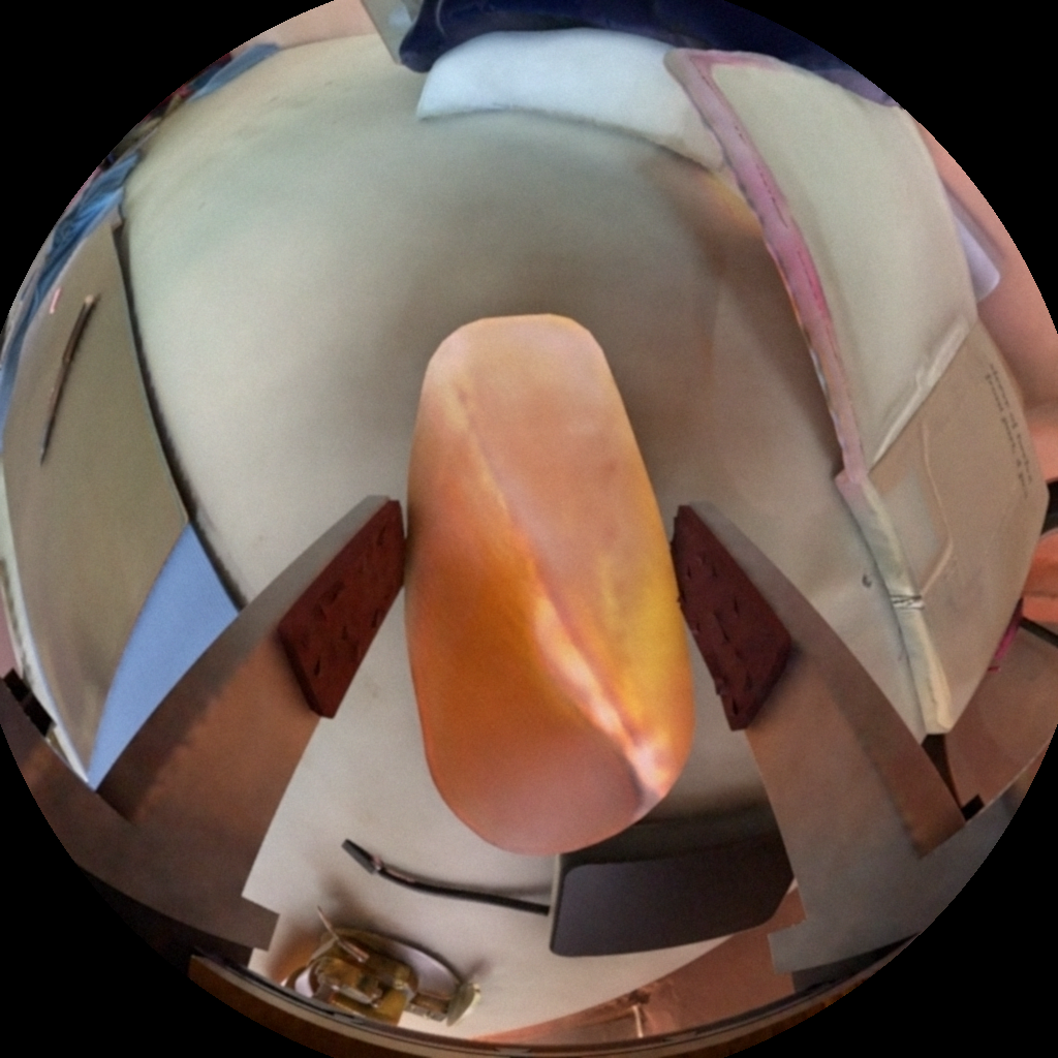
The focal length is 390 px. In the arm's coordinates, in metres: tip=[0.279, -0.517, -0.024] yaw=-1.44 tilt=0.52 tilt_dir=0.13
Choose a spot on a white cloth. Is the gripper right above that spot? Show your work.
White cloth: at (668, 122)
Spot straight below the gripper: (539, 546)
Offset right in the picture ≈ 0.065 m
Offset up in the picture ≈ 0.210 m
Picture right, in the arm's axes = (cos(yaw), sin(yaw)) = (cos(-1.44), sin(-1.44)) = (0.130, -0.991)
Picture up, in the arm's axes = (-sin(yaw), cos(yaw)) = (0.991, 0.130)
Move = offset right * picture right + offset up * picture up = 0.065 * (0.130, -0.991) + 0.210 * (0.991, 0.130) = (0.217, -0.037) m
Goal = tip + move = (0.279, -0.517) + (0.217, -0.037) = (0.496, -0.554) m
Distance to move = sqrt(0.217^2 + (-0.037)^2) = 0.220 m
Lined up (within 0.02 m)? 0.220 >= 0.02, so no
